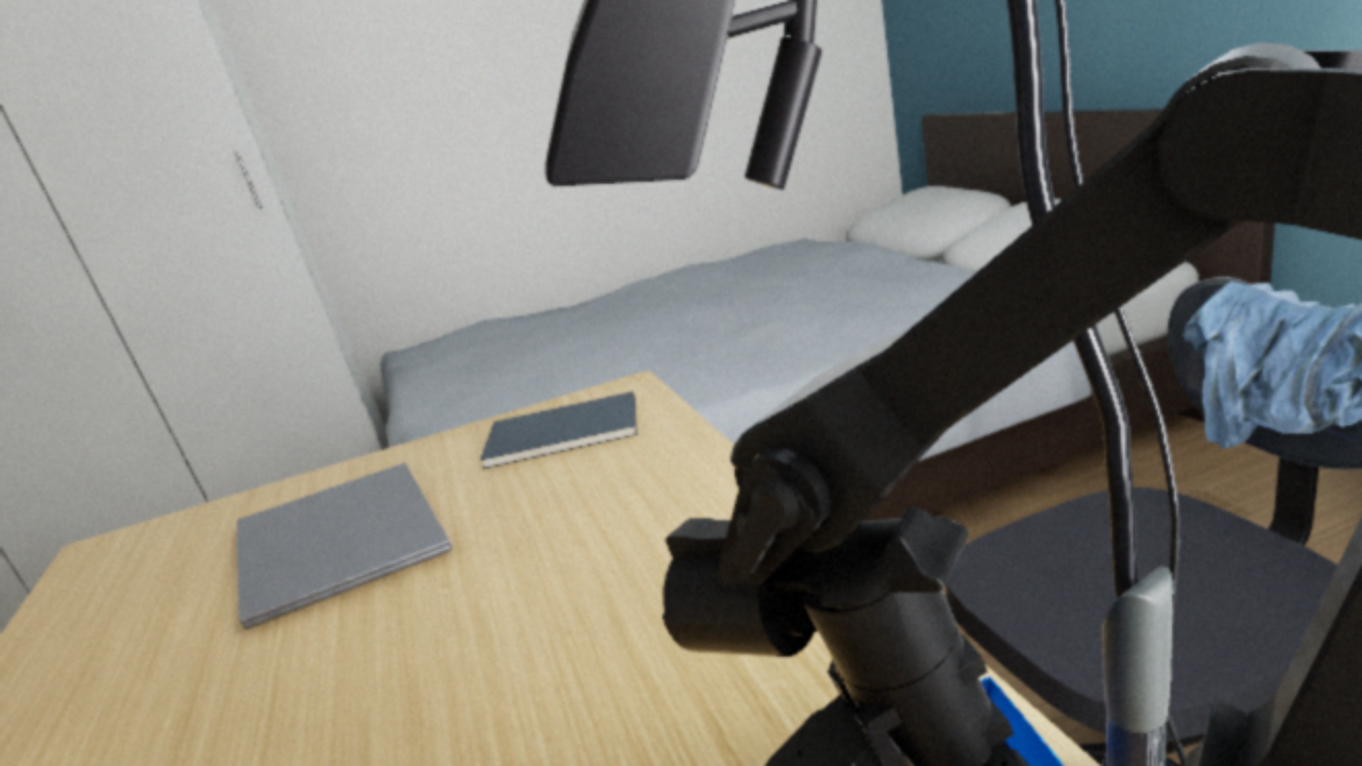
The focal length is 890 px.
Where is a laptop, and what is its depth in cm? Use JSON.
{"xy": [388, 525], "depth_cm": 104.7}
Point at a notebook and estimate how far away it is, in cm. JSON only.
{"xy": [601, 426], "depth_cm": 122.5}
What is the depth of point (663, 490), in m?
1.042
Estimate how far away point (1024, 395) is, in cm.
211.0
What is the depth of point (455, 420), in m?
2.056
